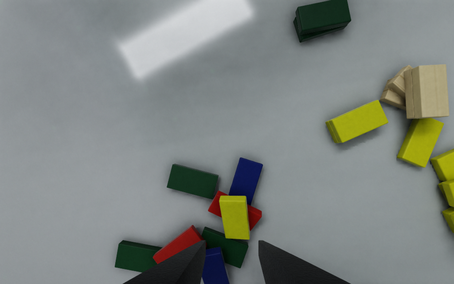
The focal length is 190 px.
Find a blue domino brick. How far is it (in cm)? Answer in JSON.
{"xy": [245, 184], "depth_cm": 17.1}
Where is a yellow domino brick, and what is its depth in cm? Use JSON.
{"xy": [236, 211], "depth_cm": 15.4}
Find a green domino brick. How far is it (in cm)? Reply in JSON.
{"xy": [200, 180], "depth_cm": 17.2}
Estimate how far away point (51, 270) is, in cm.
18.2
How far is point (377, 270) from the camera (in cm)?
17.5
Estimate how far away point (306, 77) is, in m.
0.18
